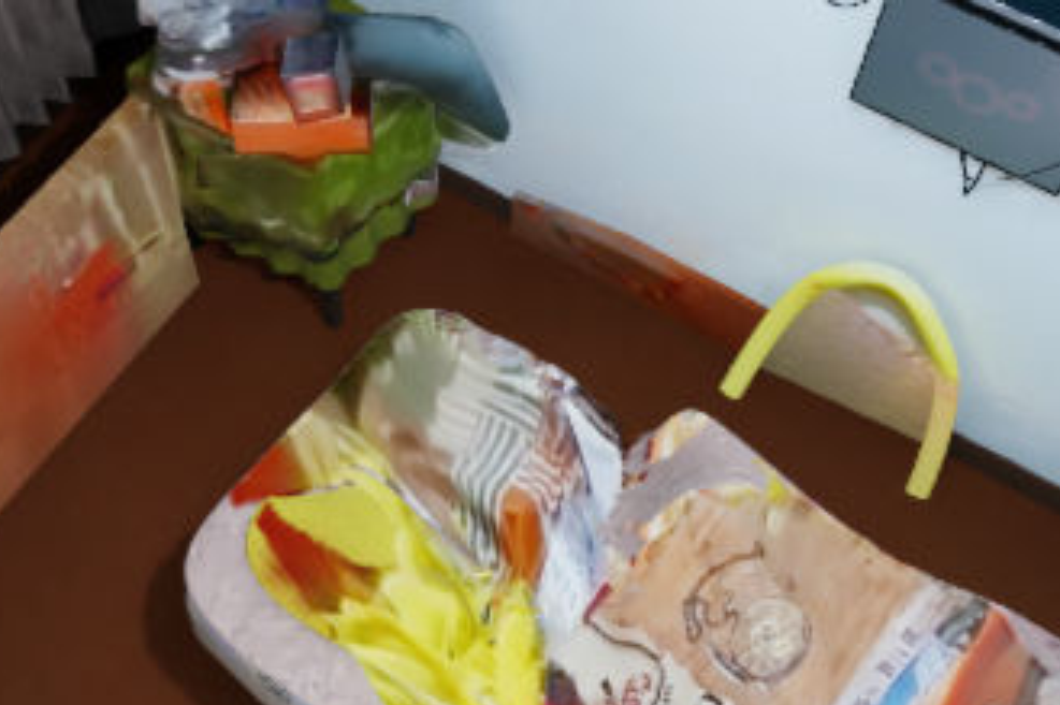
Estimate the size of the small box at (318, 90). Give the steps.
Actual span ≈ 17.4 cm
Endpoints: (307, 35), (324, 121)
Span in the image = √((324 − 307)² + (121 − 35)²) = 88 px
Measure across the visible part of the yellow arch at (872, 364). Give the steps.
Actual span ≈ 45.4 cm
Endpoints: (770, 310), (956, 409)
Span in the image = √((956 − 770)² + (409 − 310)²) = 211 px
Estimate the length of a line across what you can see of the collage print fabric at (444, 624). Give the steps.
Actual span ≈ 65.7 cm
Endpoints: (265, 499), (547, 696)
Span in the image = √((547 − 265)² + (696 − 499)²) = 344 px
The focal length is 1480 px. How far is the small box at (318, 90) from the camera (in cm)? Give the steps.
Depth = focal length × actual span ÷ span in the image = 1480 × 17.4 ÷ 88 = 292.6 cm
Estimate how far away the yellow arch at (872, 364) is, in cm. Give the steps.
Depth = focal length × actual span ÷ span in the image = 1480 × 45.4 ÷ 211 = 318.4 cm
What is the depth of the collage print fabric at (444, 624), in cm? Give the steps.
Depth = focal length × actual span ÷ span in the image = 1480 × 65.7 ÷ 344 = 282.7 cm
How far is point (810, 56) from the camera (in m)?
2.73
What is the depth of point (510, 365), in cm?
299.4
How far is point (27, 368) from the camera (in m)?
3.16
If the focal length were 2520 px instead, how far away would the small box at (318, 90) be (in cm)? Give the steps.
Depth = focal length × actual span ÷ span in the image = 2520 × 17.4 ÷ 88 = 498.3 cm
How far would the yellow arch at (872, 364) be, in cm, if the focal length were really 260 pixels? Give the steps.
Depth = focal length × actual span ÷ span in the image = 260 × 45.4 ÷ 211 = 55.9 cm
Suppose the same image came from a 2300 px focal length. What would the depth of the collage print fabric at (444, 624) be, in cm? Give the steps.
Depth = focal length × actual span ÷ span in the image = 2300 × 65.7 ÷ 344 = 439.3 cm
